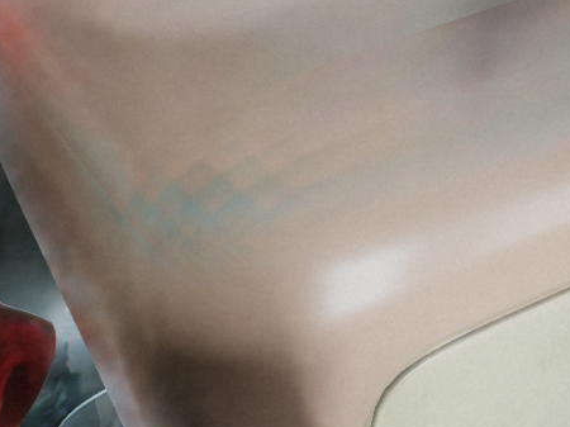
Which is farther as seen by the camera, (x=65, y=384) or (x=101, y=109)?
(x=65, y=384)

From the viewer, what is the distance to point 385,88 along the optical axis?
0.303 ft

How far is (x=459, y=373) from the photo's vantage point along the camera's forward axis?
0.095 m

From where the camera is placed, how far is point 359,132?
0.287 feet

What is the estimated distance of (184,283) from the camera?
83mm

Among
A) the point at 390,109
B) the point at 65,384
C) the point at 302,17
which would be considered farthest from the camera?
the point at 65,384

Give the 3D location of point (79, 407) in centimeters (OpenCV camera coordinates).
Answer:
(-23.9, 22.5, 66.3)

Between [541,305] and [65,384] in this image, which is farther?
[65,384]

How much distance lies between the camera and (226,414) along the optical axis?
8.9cm

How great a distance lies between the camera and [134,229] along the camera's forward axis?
88mm

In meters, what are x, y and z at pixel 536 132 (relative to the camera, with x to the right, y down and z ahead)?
(0.037, -0.012, 0.091)

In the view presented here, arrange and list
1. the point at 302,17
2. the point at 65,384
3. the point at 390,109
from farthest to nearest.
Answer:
the point at 65,384, the point at 302,17, the point at 390,109

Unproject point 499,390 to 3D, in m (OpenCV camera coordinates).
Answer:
(0.036, 0.030, 0.103)

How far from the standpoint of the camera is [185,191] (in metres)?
0.085

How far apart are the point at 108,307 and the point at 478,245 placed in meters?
0.059

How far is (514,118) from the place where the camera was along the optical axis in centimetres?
9.1

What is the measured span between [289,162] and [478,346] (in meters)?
0.041

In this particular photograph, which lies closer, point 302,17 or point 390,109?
point 390,109

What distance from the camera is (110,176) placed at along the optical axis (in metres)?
0.095

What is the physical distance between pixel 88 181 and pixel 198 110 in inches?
0.91

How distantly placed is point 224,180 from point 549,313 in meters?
0.056

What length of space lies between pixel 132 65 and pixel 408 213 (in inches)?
2.32

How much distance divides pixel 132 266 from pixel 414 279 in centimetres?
4.1
